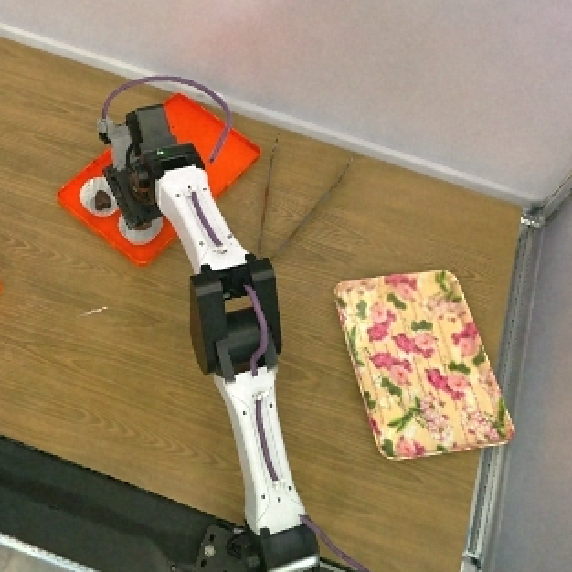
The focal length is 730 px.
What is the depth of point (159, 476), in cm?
103.5
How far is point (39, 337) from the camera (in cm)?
111.7
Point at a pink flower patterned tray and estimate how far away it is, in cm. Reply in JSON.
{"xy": [428, 326], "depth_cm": 116.9}
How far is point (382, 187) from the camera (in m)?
1.295
